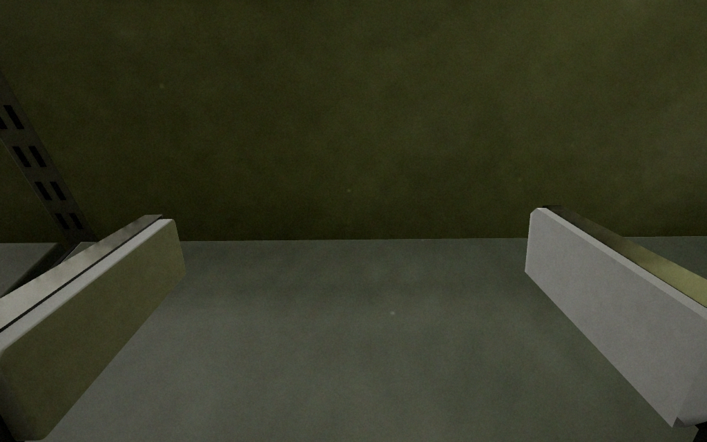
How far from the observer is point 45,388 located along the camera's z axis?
1.73 inches

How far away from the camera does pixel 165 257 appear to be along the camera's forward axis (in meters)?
0.073

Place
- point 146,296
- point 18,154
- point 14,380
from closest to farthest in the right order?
point 14,380 → point 146,296 → point 18,154

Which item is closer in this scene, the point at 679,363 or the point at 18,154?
the point at 679,363

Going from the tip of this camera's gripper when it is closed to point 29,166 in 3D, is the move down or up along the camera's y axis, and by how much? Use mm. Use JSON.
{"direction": "up", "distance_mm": 39}

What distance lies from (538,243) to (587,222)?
0.40 inches

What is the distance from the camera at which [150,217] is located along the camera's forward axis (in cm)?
7.6

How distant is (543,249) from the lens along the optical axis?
74 millimetres

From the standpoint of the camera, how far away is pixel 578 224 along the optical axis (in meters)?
0.068

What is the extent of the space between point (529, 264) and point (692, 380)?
0.039 metres

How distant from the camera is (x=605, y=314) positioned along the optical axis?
56 mm

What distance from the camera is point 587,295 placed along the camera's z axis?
0.198 ft

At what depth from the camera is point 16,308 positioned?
4.5cm

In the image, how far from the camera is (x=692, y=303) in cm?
4.3

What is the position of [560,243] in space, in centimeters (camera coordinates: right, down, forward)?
(4.1, 0.4, 6.8)

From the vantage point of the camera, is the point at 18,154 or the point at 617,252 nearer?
the point at 617,252

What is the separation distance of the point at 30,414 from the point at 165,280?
0.107 feet

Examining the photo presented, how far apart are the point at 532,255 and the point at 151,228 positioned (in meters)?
0.083

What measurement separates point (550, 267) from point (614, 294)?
0.057ft

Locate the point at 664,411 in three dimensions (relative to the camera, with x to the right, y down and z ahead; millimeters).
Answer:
(41, 25, 46)

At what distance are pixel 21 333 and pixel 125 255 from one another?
20 millimetres

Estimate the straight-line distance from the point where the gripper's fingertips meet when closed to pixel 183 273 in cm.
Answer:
4.1

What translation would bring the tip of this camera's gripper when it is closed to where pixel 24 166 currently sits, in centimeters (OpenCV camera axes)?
(-21.0, -4.0, 14.0)

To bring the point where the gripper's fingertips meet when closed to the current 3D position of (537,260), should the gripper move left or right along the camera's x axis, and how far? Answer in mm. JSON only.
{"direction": "right", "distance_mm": 40}

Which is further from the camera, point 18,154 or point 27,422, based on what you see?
point 18,154

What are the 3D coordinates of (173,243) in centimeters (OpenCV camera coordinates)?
(-4.0, 0.5, 7.7)

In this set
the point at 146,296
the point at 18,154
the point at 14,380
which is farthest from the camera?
the point at 18,154
